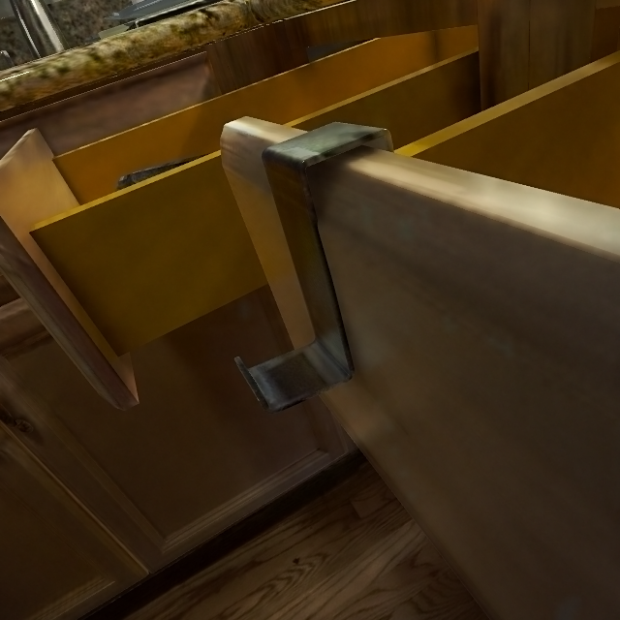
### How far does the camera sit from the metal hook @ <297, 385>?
That's 134 mm.

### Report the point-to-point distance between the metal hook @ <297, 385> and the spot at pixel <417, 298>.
My estimate is 67 mm.

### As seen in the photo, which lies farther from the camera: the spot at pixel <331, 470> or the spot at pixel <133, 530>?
The farther one is the spot at pixel <331, 470>.

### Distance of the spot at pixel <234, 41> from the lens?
Close to 518 mm.

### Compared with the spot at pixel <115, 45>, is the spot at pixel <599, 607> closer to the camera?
yes

